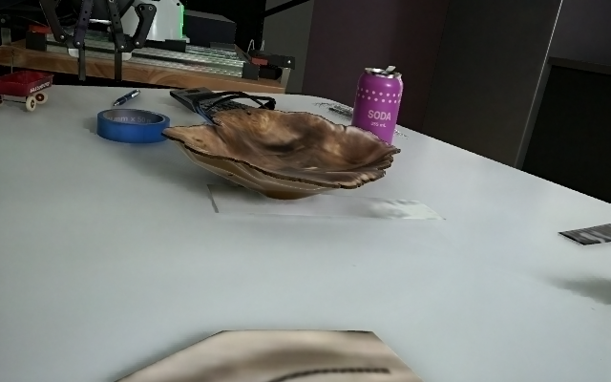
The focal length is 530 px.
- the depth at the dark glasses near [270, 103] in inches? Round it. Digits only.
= 33
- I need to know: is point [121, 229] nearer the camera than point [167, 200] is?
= yes
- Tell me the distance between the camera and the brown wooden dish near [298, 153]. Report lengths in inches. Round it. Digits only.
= 27
